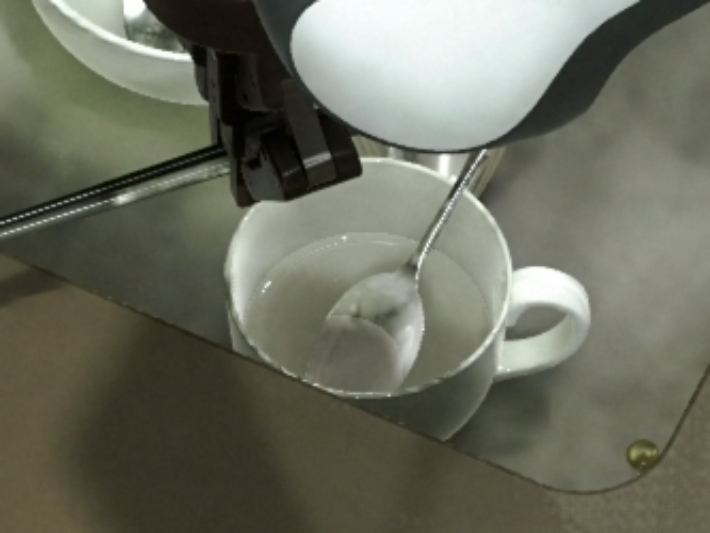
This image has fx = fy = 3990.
### How distant is the spoon seen at 406,325 from the spot at pixel 82,331? No need to be exact.
About 0.2 metres.

### Who is nearer to the camera, the chopstick seen at 69,216 or the spoon seen at 406,325?
The chopstick.

### If you measured straight from the chopstick seen at 69,216 to the spot at pixel 617,111 with a ruler, what would you get? No need to be exact.
About 0.4 metres.

### In three-dimensional space, how far apart are the spot at pixel 84,192 and the spot at pixel 348,3? No need to be exact.
About 0.3 metres.

### Depth order question: does the spot at pixel 97,395 come after the spot at pixel 348,3 going away from the camera? Yes or no?
Yes.

### the depth at the spot at pixel 574,116? No need to be exact.
About 1.1 metres.

### How far off is the spot at pixel 84,192 from whoever took this picture? No need to be exact.
About 1.3 metres.

